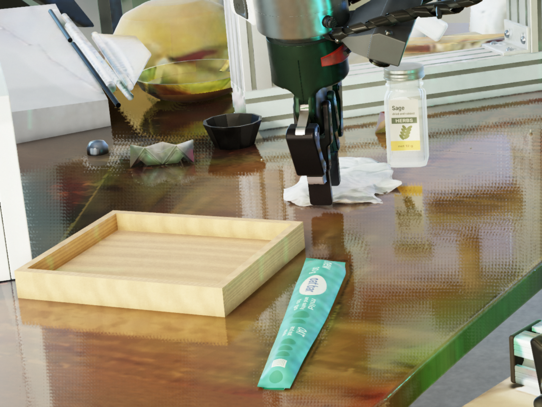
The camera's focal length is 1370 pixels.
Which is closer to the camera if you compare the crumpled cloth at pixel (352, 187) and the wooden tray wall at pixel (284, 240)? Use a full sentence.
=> Of the two, the crumpled cloth at pixel (352, 187) and the wooden tray wall at pixel (284, 240), the one nearest the camera is the wooden tray wall.
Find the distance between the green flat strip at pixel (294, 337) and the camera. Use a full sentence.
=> Along the camera's viewing axis, the green flat strip at pixel (294, 337) is 103 centimeters out.
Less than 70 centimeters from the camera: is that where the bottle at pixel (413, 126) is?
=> No.
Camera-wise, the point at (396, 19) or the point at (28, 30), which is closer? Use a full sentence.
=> Out of the point at (396, 19) and the point at (28, 30), closest to the camera is the point at (396, 19).
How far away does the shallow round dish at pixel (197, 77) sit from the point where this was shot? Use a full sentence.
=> Seen from the camera, the shallow round dish at pixel (197, 77) lies at a depth of 195 centimeters.
